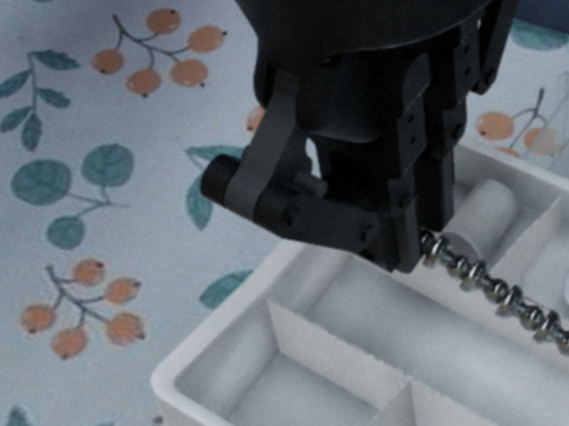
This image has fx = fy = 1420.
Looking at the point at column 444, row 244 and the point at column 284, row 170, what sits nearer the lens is the point at column 284, row 170.
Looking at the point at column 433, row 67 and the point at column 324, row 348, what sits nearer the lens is the point at column 433, row 67.
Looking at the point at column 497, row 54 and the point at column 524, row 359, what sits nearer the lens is the point at column 497, row 54.
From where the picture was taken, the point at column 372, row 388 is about 48.0 centimeters away.
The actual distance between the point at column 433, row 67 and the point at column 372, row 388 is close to 14.0 centimeters.
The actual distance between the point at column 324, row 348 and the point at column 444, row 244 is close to 6.6 centimeters.
